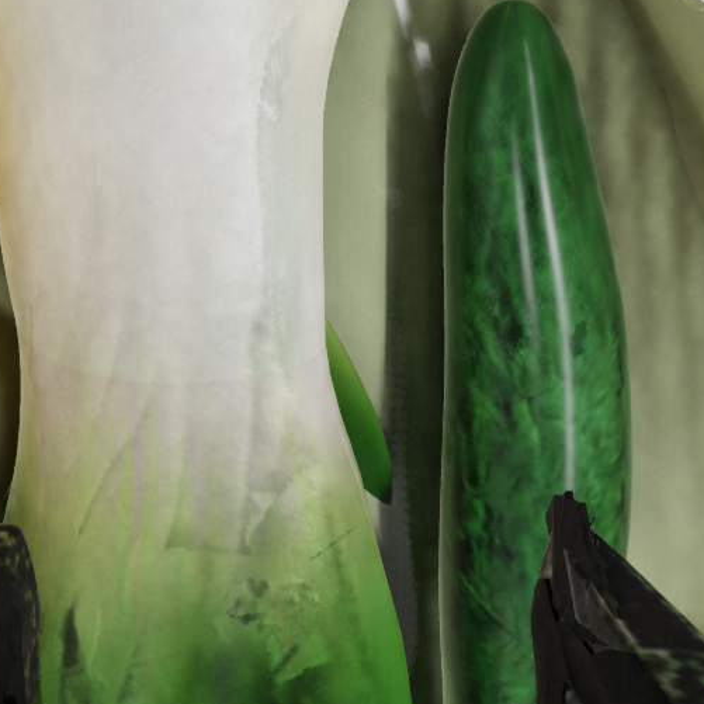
The surface at (226, 291) is at a depth of 10 cm.
The surface at (558, 273) is at a depth of 12 cm.
Measured from the camera, the surface at (201, 31) is 9 cm away.
Seen from the camera, the surface at (138, 106) lies at a depth of 9 cm.
The camera sees the surface at (146, 621) at a depth of 11 cm.
